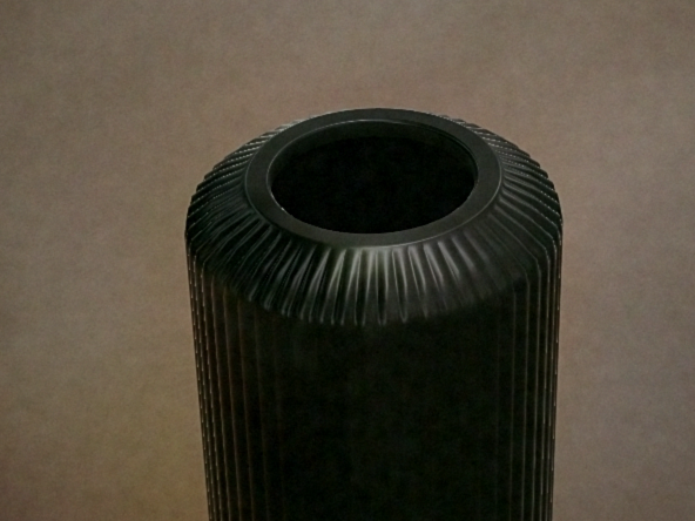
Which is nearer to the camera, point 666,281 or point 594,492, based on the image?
point 594,492

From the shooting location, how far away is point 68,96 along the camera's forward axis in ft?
3.100

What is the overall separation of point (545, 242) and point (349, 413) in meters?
0.061

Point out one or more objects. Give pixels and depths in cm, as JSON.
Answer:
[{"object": "black vase", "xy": [341, 292], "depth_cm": 44.8}]

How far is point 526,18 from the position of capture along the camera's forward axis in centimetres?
100.1

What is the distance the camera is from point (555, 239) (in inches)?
18.65

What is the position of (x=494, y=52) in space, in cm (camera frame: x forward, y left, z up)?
(97.1, -7.2, 10.1)

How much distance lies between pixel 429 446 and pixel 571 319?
1.059ft

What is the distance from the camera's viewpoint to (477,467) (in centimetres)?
47.6

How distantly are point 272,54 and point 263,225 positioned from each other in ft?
1.707

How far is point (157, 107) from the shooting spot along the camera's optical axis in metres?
0.934

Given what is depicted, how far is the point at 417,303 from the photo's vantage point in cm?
44.8

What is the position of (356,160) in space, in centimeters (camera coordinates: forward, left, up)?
(52.9, -0.2, 2.7)

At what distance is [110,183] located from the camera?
2.878 feet

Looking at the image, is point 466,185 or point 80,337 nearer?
point 466,185

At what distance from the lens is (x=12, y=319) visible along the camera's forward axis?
79.2 cm

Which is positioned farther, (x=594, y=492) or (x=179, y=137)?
(x=179, y=137)

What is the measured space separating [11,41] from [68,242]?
0.193 metres
